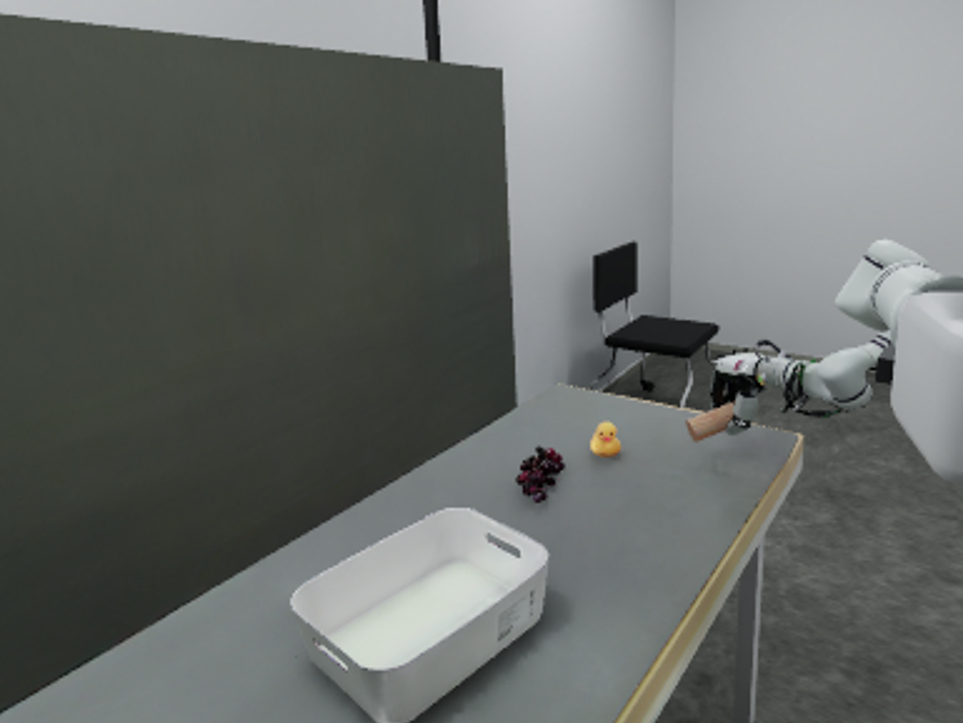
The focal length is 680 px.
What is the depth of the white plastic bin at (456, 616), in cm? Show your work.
Real size ≈ 29.4 cm
Edges: (327, 675), (514, 530)
Apparent size = √((514 - 327)² + (675 - 530)²) = 237 px
Depth = focal length × real size / apparent size = 680 × 29.4 / 237 = 84.4 cm
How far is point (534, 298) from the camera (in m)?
3.000
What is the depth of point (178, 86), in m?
1.038
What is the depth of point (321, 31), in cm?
187.7
